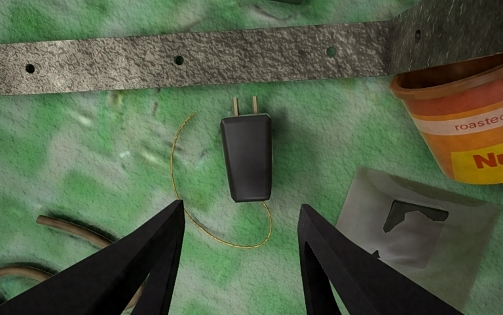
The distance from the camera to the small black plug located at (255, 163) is 0.143 m.
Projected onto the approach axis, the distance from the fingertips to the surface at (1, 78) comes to 0.069 m.
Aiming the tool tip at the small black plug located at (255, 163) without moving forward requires 0.006 m right and 0.005 m up.
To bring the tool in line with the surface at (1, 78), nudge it left.
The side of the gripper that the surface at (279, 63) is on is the right.
